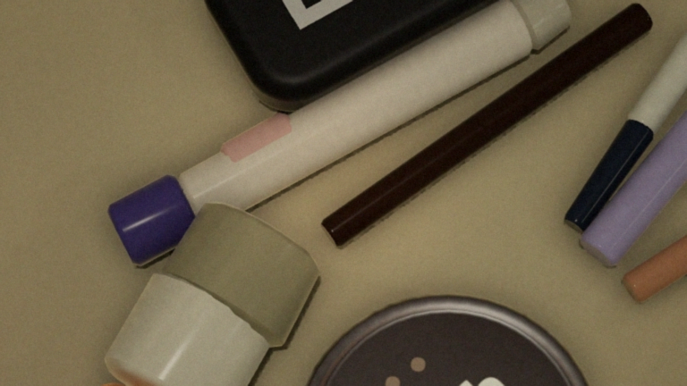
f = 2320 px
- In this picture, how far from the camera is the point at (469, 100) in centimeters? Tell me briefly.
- Estimated at 56.4 centimetres.
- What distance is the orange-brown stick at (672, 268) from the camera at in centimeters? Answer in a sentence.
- It's 54.5 centimetres away.
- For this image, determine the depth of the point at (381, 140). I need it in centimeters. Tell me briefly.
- 56.2 centimetres, roughly.
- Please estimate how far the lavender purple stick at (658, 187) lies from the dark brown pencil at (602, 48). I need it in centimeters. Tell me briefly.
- 3.7 centimetres or so.
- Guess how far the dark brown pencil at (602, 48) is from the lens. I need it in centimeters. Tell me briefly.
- 55.8 centimetres.
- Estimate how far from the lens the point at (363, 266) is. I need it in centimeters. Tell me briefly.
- Approximately 55.4 centimetres.
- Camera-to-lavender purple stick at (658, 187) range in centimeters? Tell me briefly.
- Close to 54.7 centimetres.
